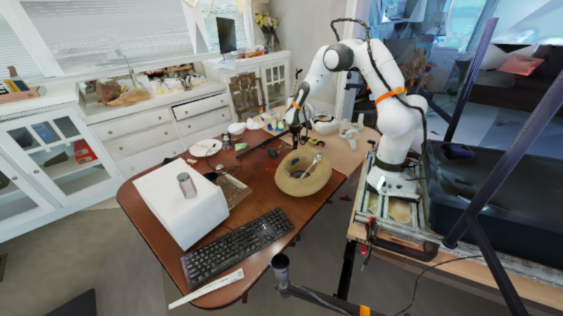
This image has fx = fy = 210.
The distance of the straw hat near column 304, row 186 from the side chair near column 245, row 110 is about 192.5 centimeters.
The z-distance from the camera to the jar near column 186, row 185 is 75.7 centimeters.
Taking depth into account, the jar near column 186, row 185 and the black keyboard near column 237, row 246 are 31.9 centimeters apart.
